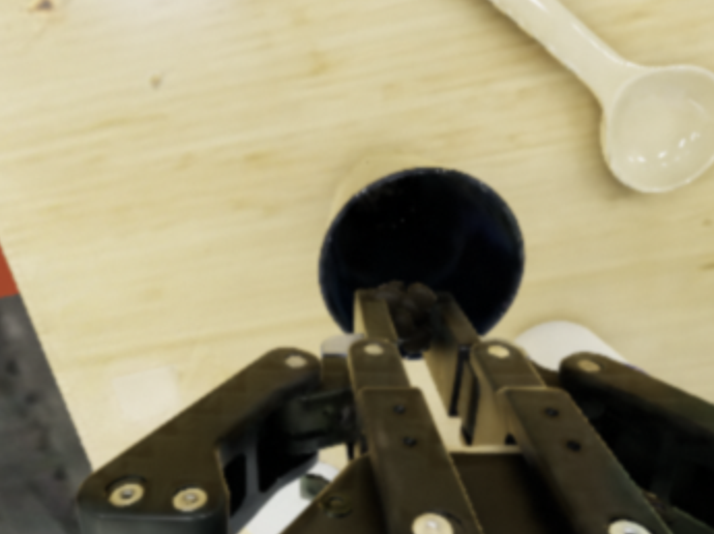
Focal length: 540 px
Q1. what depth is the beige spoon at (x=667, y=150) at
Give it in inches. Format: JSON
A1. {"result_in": 13.1}

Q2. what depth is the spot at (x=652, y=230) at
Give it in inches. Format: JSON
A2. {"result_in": 13.9}

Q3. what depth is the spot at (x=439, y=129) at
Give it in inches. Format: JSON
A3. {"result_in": 12.6}

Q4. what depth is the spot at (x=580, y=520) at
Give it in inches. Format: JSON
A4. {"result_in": 3.1}

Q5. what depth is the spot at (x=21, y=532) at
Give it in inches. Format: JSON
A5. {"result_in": 55.5}

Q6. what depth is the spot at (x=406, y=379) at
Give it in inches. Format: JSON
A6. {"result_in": 4.5}

